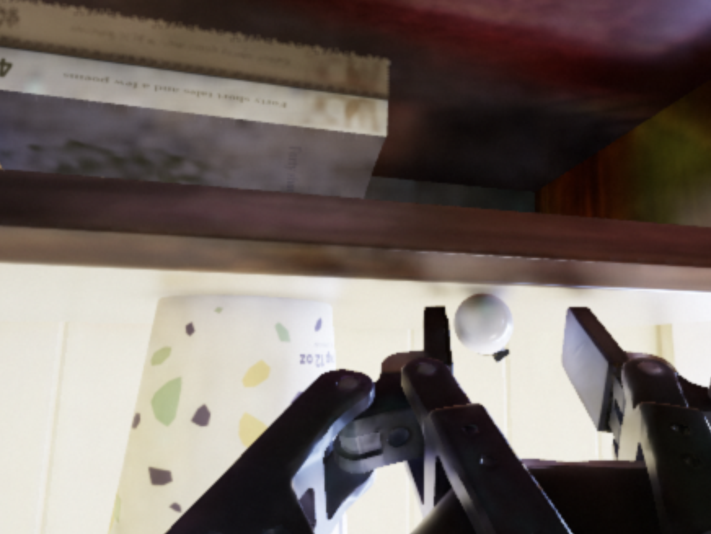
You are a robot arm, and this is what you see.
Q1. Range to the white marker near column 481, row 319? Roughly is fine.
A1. Around 14 centimeters

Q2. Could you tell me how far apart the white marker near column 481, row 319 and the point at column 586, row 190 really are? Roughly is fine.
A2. Around 25 centimeters

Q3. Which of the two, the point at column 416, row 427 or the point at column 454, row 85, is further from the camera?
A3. The point at column 454, row 85

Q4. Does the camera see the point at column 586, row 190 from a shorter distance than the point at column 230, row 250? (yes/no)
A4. No

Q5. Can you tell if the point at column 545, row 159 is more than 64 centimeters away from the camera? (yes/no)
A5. No

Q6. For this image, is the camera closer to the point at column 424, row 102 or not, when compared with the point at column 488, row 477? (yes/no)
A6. No

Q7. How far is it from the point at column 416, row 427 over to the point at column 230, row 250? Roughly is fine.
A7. Around 6 centimeters

